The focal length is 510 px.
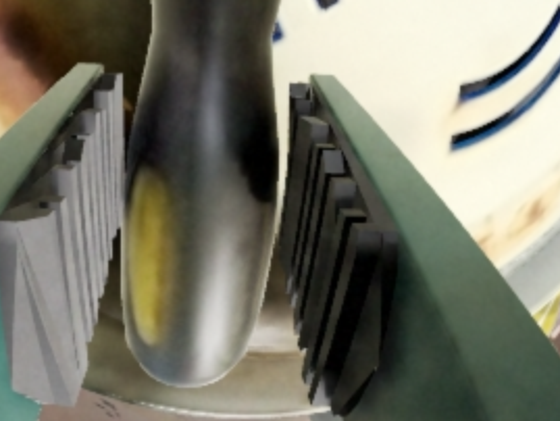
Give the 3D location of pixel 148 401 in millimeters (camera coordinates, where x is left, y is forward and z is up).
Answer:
(31, 118, -47)

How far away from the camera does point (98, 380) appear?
10.9cm

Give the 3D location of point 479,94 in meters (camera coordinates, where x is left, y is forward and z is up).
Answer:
(-0.056, 0.133, 0.030)

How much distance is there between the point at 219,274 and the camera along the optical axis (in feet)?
0.262

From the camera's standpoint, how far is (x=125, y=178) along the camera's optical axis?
80 millimetres

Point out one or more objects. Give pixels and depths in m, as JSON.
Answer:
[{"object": "yellow black screwdriver", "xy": [200, 286], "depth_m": 0.080}]

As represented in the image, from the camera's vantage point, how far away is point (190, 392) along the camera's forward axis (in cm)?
12.9

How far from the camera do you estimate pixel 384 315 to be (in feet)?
0.133

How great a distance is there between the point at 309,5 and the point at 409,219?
7.0cm

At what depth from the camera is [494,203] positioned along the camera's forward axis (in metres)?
0.161

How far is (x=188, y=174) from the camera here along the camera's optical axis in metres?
0.072

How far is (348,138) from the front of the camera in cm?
5.7

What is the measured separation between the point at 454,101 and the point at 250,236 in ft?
0.259

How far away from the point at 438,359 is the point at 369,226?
0.043 ft

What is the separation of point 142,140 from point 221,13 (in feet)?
0.073
